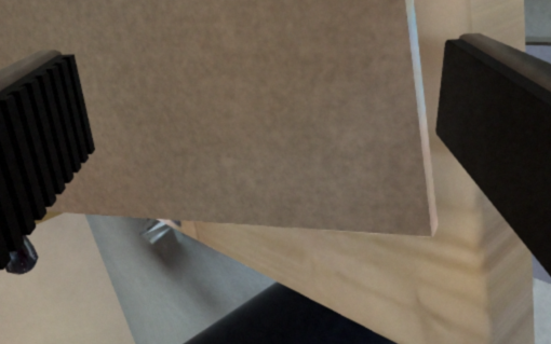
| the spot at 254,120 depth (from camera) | 15.6cm |
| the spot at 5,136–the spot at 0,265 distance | 1.8cm |
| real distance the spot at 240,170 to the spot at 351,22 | 6.4cm |
